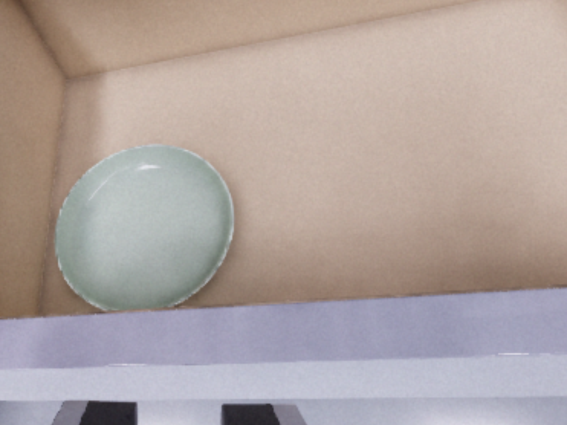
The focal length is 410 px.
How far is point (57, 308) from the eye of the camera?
385mm

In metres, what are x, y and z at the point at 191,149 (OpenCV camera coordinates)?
(-0.117, -0.075, 0.481)

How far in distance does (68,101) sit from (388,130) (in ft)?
1.326

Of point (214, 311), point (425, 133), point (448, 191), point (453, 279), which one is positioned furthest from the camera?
point (425, 133)

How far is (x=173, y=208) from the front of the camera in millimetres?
440

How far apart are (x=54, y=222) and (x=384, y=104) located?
40.0 centimetres

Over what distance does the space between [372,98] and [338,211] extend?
147mm

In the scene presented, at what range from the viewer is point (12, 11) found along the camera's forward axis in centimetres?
40.4

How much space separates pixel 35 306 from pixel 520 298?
417 mm

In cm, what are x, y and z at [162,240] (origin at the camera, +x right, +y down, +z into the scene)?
(-13.6, 3.1, 42.2)

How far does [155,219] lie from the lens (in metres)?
0.433

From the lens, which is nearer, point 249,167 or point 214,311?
point 214,311

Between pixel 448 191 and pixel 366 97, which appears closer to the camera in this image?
pixel 448 191

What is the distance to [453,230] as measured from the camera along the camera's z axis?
446 millimetres

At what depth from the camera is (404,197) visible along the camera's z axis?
0.460 metres

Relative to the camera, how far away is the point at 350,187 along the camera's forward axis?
1.522 ft

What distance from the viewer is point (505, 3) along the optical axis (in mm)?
577
